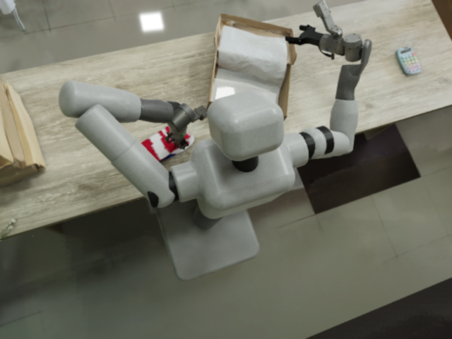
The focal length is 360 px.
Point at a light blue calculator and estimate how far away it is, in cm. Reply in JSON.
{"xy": [409, 62], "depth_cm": 166.7}
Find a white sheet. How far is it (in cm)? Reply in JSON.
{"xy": [265, 62], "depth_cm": 144.1}
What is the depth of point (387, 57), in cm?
168.1
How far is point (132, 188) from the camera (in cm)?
133.9
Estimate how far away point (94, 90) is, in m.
0.863
